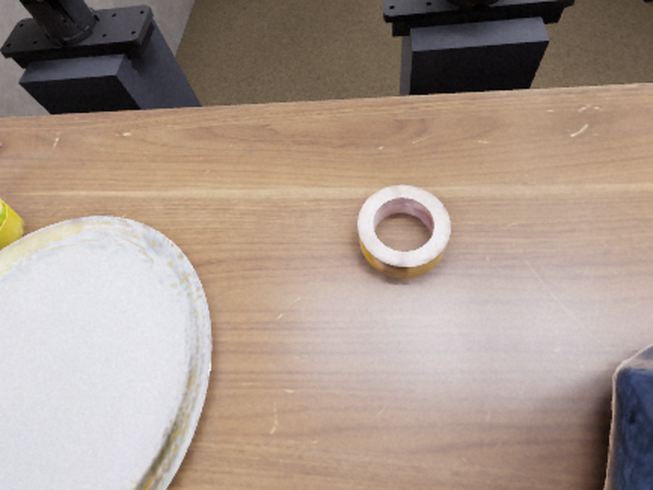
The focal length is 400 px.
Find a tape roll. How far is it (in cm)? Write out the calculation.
Pixel: (415, 260)
Opposite edges: (404, 185), (404, 278)
Apparent span = 278 - 185 = 93 px
Physical span ≈ 7.4 cm
Distance from the camera = focal length · physical span / apparent span = 400 · 7.4 / 93 = 31.8 cm
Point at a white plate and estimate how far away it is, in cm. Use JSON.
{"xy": [65, 397], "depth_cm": 30.7}
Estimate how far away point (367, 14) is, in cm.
183.0
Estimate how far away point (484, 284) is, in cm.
30.5
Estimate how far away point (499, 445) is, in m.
0.254
